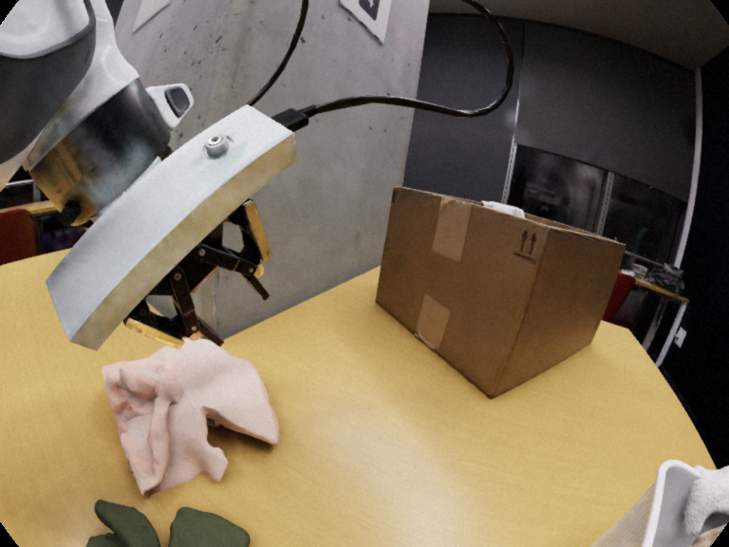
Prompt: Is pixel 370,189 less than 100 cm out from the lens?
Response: yes

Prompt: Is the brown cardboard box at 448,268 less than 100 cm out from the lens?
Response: yes

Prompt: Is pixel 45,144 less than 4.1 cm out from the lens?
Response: no

